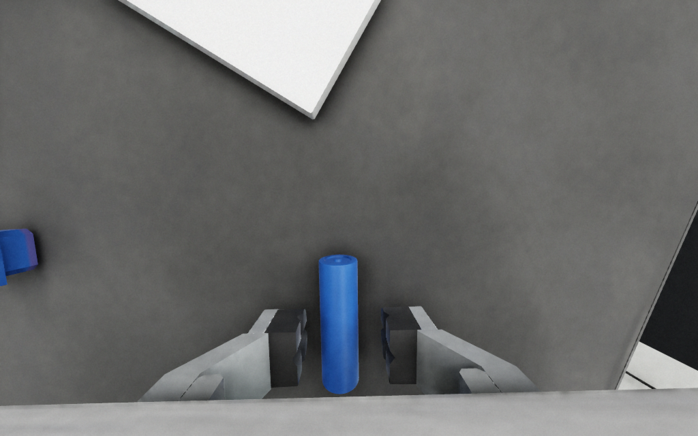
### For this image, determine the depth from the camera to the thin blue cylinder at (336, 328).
82mm

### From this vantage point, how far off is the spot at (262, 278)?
97mm

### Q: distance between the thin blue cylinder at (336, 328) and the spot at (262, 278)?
39mm

